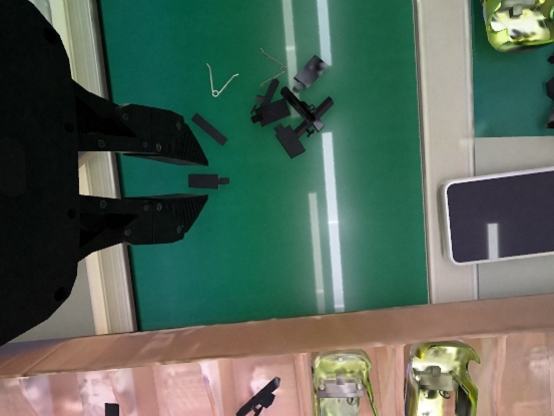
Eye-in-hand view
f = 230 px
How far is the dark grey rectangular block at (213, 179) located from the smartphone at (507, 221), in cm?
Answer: 27.1 cm.
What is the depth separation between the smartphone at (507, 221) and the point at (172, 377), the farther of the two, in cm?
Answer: 4.8 cm.
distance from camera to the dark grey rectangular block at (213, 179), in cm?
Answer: 22.7 cm.
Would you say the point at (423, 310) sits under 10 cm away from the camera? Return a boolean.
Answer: False
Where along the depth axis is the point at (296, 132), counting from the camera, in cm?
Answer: 21.2 cm.
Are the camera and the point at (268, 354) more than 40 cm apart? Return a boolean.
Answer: False
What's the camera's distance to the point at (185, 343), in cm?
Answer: 21.4 cm.
